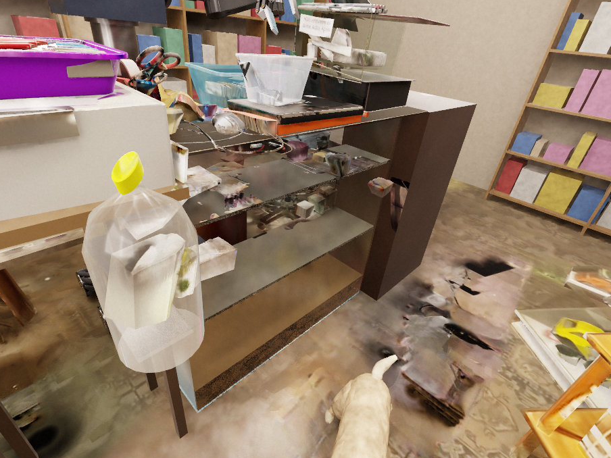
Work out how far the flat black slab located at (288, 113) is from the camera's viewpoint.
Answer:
791 mm
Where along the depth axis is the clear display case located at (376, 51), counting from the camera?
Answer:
1019 mm
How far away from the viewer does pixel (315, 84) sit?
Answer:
1205 mm
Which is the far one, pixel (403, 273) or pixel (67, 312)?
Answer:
Pixel (403, 273)
